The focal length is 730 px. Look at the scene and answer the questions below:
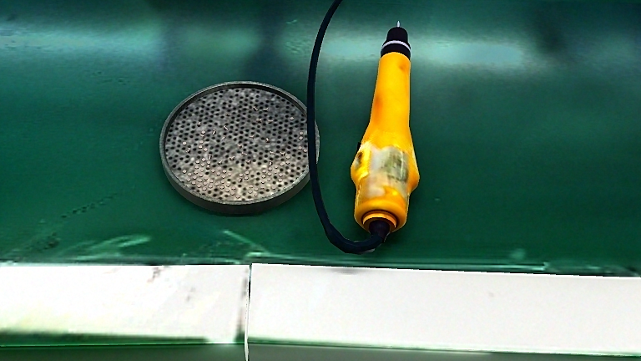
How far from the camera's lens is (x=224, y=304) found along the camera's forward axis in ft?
1.588

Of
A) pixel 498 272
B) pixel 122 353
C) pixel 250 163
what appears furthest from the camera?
pixel 250 163

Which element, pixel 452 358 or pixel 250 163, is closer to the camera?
pixel 452 358

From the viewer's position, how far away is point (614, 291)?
1.650 feet

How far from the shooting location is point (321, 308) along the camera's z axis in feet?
1.598

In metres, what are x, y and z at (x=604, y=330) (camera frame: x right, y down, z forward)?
(0.189, 0.100, 0.485)

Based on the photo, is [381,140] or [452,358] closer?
[452,358]

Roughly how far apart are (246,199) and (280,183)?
0.093 feet

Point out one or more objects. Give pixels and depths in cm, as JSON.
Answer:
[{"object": "round gray perforated disc", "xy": [194, 185], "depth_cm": 53.9}, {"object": "black screwdriver cord", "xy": [342, 241], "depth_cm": 48.6}, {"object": "yellow electric screwdriver", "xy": [391, 187], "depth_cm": 50.8}]

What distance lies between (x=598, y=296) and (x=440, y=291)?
0.359 feet

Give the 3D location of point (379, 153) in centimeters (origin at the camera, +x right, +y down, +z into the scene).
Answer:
(4.3, -2.0, 52.8)

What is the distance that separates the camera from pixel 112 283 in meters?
0.490

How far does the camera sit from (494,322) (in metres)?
0.485

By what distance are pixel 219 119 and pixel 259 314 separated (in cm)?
17.3

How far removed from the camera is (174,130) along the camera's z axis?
0.570 meters

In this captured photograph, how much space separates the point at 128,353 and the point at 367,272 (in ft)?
0.550

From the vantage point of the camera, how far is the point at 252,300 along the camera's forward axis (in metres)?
0.489

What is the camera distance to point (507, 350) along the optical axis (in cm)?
47.4
